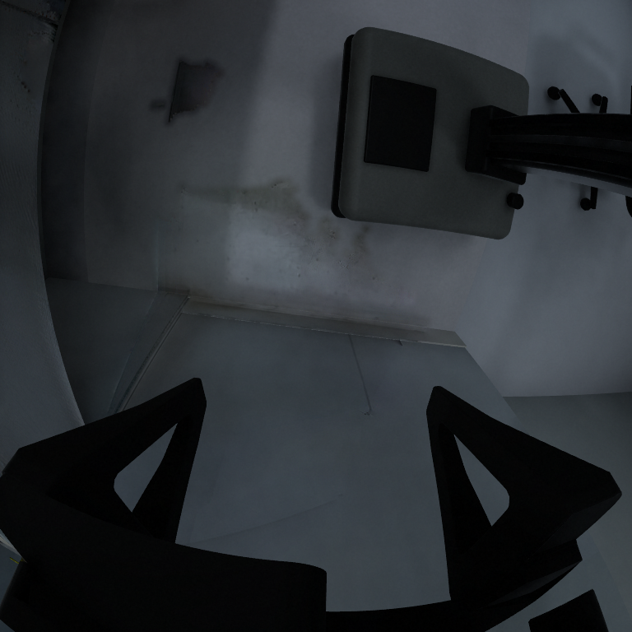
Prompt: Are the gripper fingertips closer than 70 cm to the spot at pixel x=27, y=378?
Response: Yes

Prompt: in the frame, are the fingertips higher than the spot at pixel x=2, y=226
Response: No

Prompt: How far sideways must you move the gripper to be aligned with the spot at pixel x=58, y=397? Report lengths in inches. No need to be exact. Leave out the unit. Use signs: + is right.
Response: -13

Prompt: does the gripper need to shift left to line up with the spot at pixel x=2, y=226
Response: Yes

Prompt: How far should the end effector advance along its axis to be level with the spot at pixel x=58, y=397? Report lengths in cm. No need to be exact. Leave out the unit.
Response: 12

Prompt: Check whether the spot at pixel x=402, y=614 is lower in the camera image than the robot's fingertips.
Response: Yes

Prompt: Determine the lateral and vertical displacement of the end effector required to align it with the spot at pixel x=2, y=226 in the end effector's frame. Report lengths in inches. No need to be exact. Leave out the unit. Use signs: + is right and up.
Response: [-12, 3]

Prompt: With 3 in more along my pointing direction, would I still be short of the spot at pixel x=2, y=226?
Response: Yes

